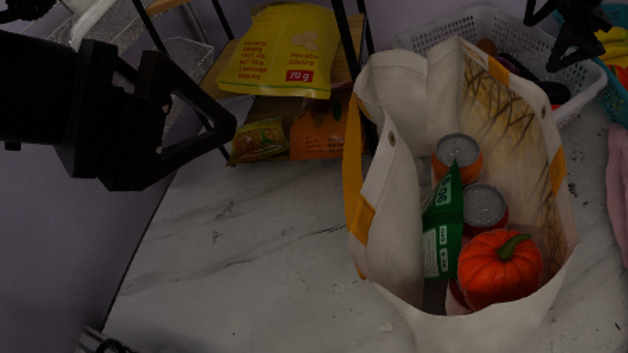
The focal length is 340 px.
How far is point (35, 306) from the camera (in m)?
0.354
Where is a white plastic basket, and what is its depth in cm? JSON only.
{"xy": [480, 27], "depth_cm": 67.3}
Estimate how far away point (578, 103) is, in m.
0.397
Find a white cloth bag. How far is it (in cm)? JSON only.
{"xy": [525, 170], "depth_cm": 31.6}
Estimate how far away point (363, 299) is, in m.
0.399
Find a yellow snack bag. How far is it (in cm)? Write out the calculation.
Position in the image: (282, 42)
Edge pixels: (237, 45), (336, 52)
Size in the image = √((336 - 237)² + (52 - 45)²) = 99 px
Physical size ≈ 14.6 cm
Distance from the camera = focal length × physical size / size in the image = 340 × 14.6 / 99 = 50.1 cm
